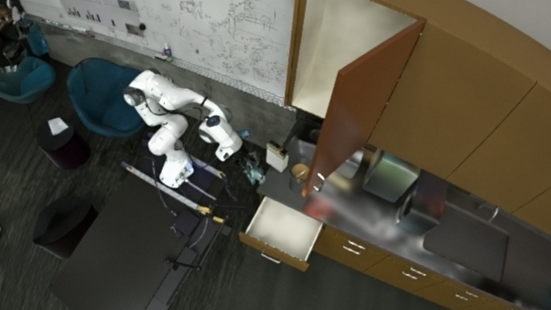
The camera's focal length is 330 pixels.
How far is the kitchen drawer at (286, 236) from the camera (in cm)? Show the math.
Actual size ≈ 42.2 cm
Edges: (252, 220), (311, 248)
Apparent size = √((311 − 252)² + (248 − 220)²) = 65 px
Depth = focal length × actual size ÷ apparent size = 330 × 42.2 ÷ 65 = 214.2 cm
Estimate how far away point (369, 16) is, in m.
1.354
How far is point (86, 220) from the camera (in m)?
2.297
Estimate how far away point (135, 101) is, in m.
1.347
